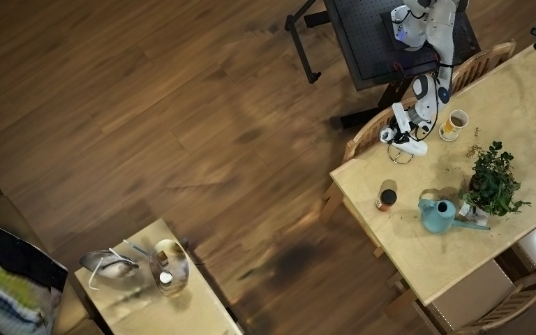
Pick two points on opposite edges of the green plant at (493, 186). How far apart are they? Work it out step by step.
Actual size ≈ 30.3 cm
Edges: (487, 151), (499, 216)
Apparent size = √((499 - 487)² + (216 - 151)²) = 66 px
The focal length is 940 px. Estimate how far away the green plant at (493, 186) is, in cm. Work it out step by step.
Depth = focal length × actual size / apparent size = 940 × 30.3 / 66 = 431.5 cm
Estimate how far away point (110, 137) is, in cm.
511.5
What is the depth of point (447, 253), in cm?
432.6
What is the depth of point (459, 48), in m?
4.617
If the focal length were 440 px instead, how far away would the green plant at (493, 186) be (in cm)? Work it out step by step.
Depth = focal length × actual size / apparent size = 440 × 30.3 / 66 = 202.0 cm
